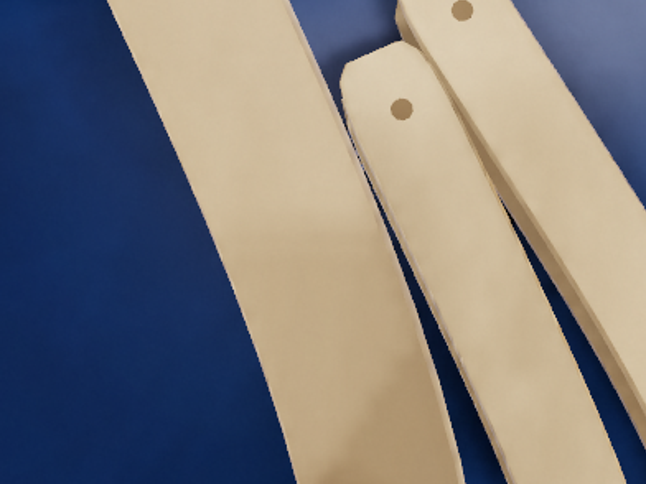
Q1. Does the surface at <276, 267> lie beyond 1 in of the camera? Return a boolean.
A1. true

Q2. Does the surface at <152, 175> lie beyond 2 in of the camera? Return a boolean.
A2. true

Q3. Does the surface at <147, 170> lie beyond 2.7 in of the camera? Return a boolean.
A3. true

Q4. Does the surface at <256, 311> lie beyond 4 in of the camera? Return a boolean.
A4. false

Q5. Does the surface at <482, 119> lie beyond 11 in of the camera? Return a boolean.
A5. false

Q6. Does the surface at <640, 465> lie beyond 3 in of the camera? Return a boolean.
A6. true

